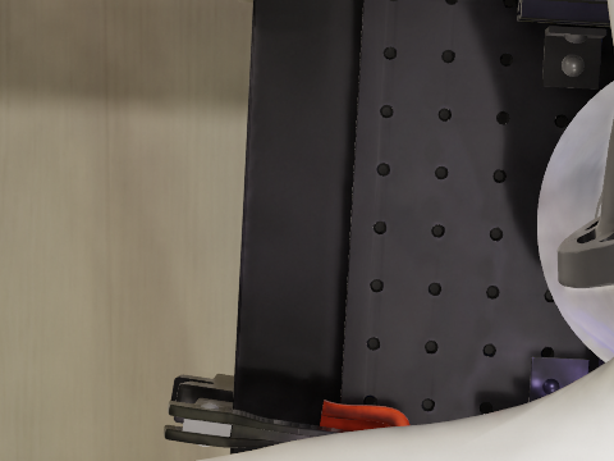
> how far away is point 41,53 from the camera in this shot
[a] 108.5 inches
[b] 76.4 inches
b
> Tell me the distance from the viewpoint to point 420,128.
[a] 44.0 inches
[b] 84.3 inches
a
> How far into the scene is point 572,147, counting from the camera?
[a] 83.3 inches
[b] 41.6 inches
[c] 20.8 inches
b
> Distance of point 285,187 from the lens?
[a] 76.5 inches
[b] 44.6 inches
b
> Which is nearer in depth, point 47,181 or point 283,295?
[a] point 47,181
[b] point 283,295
b
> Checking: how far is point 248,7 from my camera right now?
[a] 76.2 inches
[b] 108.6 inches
a
